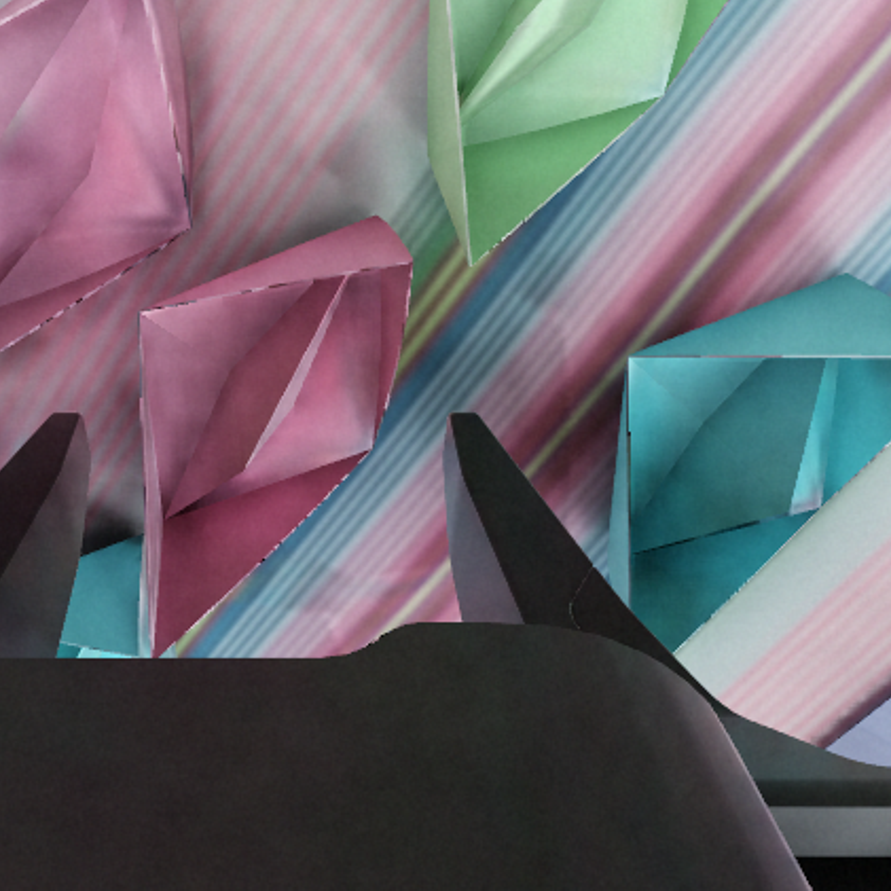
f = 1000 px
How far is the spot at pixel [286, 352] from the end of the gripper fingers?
About 0.013 m straight-line.
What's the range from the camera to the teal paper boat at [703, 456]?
Somewhere near 0.163 m.
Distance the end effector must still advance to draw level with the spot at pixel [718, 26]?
0.041 m ahead.
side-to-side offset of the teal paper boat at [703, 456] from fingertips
From here, 0.070 m to the right.
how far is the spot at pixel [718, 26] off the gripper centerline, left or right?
Should be 0.067 m to the right.
